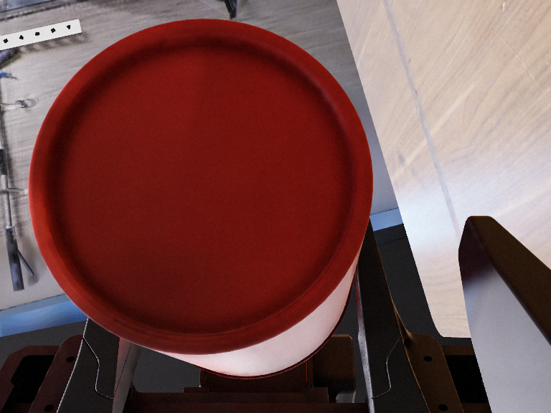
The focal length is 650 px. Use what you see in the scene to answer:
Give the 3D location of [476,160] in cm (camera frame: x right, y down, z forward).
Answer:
(17.9, -4.1, 57.6)

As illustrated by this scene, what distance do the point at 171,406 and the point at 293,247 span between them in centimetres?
15.3

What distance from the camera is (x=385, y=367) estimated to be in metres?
0.191

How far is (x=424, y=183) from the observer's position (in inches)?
29.62

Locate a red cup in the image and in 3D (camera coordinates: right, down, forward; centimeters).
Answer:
(216, 145), at (-0.9, -0.9, 9.9)

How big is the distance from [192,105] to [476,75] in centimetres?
47.4

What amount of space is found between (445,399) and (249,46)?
15.4 cm

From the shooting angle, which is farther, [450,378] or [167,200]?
[450,378]

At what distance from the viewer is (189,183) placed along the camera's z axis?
9.8 cm

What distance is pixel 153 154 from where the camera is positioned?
9.9cm

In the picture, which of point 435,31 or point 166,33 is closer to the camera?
point 166,33

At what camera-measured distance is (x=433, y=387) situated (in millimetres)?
217

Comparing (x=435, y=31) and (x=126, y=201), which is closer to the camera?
(x=126, y=201)

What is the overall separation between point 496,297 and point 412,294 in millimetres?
1968

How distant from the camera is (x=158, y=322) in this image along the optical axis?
0.307 feet

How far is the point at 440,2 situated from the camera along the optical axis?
566 mm

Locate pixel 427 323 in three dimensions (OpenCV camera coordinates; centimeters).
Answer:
(46.8, 36.2, 200.2)

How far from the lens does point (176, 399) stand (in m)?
0.242
